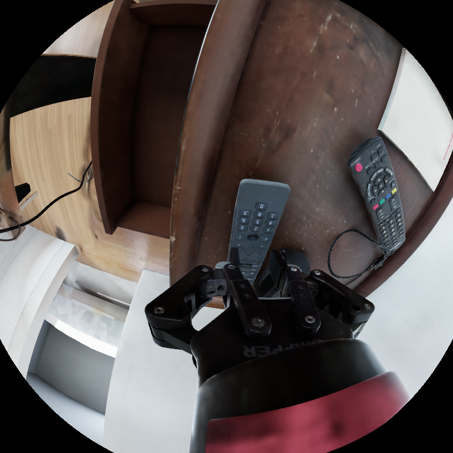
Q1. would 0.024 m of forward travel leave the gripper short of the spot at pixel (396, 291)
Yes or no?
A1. yes

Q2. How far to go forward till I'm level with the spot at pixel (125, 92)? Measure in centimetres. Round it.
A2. 6 cm

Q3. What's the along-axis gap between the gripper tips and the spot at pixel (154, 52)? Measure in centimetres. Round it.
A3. 6 cm

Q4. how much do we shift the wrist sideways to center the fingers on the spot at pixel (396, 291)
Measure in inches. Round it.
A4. right 14 in

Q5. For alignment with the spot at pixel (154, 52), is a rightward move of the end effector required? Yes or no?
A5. no

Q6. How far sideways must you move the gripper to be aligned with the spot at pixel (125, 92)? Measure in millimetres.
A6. left 172 mm

